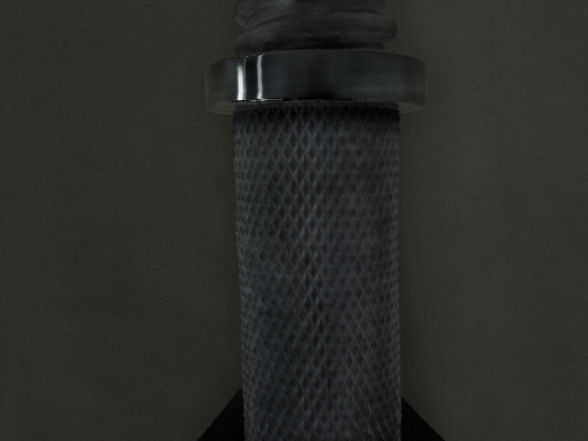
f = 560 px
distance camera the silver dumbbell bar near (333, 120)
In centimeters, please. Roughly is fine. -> 7
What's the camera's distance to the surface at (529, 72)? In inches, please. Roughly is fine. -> 5
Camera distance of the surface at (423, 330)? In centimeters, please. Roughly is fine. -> 14
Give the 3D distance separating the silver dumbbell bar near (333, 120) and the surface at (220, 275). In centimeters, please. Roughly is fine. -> 7
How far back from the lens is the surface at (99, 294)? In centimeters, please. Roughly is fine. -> 14
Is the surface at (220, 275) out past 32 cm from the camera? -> Nope
